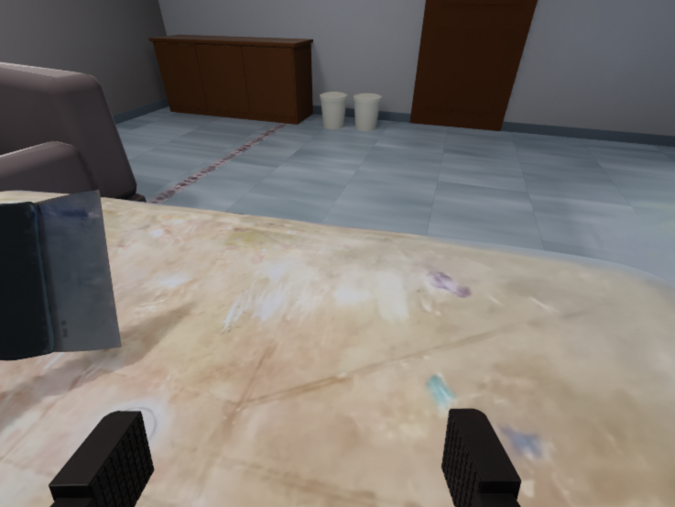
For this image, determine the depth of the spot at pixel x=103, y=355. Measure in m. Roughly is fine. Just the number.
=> 0.39
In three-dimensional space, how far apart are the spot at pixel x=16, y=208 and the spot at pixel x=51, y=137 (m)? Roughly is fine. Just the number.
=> 1.41
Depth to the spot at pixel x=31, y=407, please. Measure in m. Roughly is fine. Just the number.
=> 0.33
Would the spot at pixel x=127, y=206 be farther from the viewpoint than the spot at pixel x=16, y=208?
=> yep
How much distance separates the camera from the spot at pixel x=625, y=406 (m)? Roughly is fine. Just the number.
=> 0.35
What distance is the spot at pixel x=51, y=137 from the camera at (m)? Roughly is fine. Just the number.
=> 1.36
